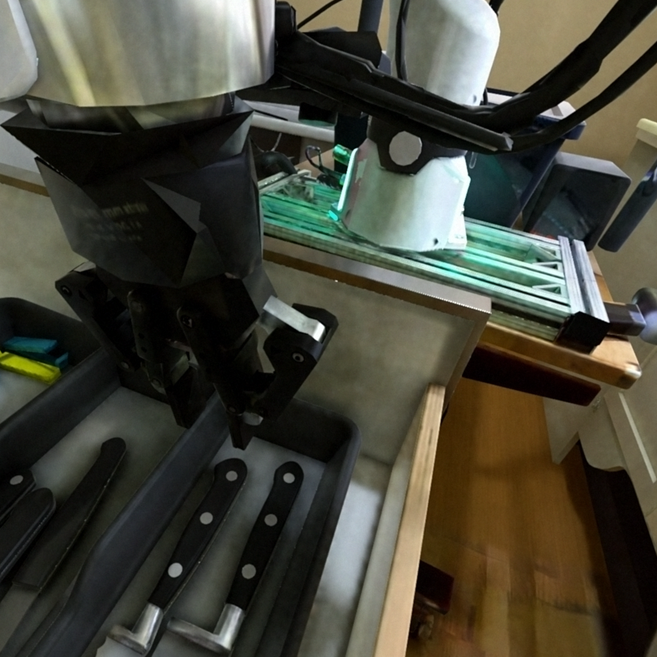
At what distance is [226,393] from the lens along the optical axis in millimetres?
192

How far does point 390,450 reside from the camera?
322mm

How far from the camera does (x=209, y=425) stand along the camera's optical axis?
294 mm

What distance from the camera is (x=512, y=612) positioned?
0.911 metres

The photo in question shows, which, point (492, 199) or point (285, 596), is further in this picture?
point (492, 199)

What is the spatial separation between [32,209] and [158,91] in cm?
30.2

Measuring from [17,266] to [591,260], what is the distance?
79.3 centimetres

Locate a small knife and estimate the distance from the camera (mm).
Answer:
[89,499], 247 mm

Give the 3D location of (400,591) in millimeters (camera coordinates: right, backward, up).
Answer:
(29, -162, -107)

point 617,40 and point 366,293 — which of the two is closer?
point 617,40

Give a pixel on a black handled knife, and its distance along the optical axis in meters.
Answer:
(0, 502), 0.233 meters

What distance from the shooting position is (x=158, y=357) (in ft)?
0.620

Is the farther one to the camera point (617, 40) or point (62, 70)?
point (617, 40)

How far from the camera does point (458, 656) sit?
32.35 inches

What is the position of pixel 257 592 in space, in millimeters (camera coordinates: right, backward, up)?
(-42, -230, -156)

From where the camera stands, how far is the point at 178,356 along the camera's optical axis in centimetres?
20.9

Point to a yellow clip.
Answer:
[19,363]

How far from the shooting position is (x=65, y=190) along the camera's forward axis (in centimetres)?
11.9

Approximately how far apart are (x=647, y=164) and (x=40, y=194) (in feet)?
5.545

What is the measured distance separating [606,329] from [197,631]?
45.1 cm
